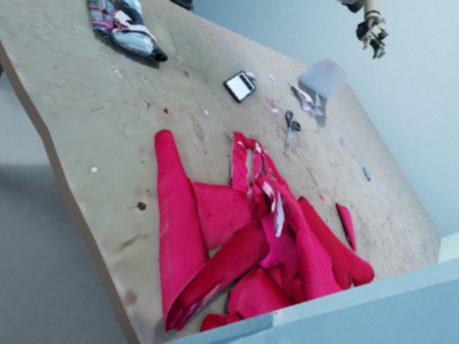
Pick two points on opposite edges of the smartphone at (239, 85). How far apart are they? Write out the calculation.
Actual size ≈ 8.0 cm
Endpoints: (232, 76), (247, 96)
Apparent size = √((247 - 232)² + (96 - 76)²) = 25 px
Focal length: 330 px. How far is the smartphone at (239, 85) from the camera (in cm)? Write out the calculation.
Distance from the camera = focal length × actual size / apparent size = 330 × 8.0 / 25 = 105.6 cm
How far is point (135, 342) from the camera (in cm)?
46.5
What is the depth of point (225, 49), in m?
1.130
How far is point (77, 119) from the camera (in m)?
0.560
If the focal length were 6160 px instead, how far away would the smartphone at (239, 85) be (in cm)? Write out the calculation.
Distance from the camera = focal length × actual size / apparent size = 6160 × 8.0 / 25 = 1971.2 cm
